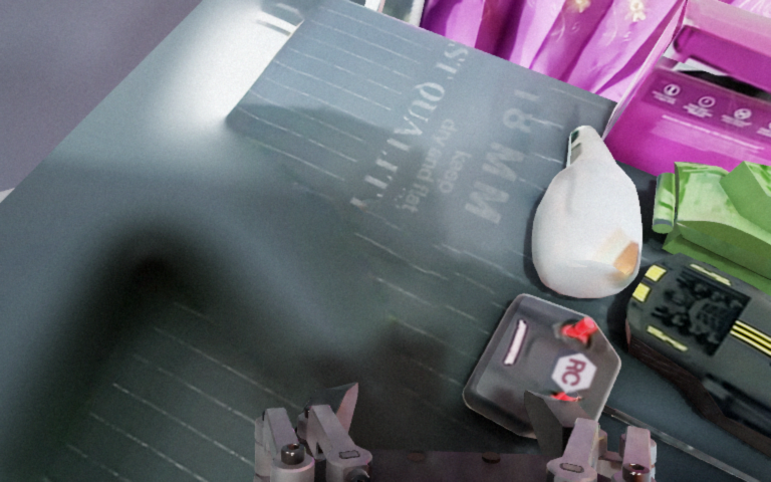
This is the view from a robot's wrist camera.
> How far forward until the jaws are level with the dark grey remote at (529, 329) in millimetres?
roughly 84 mm
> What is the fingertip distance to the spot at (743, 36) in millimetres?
roughly 282 mm
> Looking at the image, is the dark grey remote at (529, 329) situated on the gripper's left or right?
right
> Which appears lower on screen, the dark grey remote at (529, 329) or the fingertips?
the fingertips
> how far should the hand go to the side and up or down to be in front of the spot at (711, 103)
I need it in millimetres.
right: 185 mm; up: 160 mm
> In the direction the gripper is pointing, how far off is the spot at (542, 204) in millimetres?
roughly 115 mm
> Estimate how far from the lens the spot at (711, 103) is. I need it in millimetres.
roughly 328 mm
